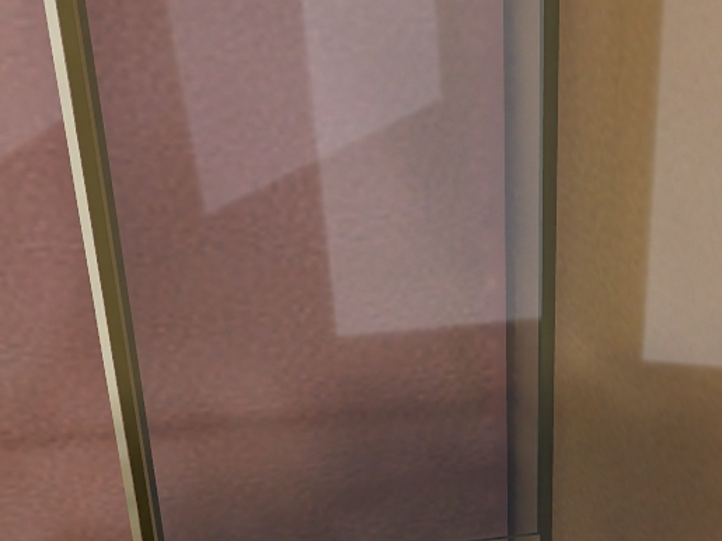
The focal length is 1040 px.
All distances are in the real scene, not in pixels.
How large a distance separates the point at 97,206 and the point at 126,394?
16 mm

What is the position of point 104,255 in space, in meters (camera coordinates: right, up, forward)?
(-0.018, 0.001, 0.076)

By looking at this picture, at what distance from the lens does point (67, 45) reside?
69 mm

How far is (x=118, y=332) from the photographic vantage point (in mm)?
79

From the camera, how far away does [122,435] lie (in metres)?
0.083

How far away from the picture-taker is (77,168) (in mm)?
73

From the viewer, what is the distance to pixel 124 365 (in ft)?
0.263

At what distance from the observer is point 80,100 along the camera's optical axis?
0.071 m

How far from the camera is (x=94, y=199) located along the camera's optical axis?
74 mm

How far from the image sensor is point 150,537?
8.8 centimetres

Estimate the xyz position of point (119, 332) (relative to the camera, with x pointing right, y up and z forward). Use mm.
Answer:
(-18, -5, 79)

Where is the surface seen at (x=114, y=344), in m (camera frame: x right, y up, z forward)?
(-0.018, -0.005, 0.079)

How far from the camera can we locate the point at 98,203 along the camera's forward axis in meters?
0.074
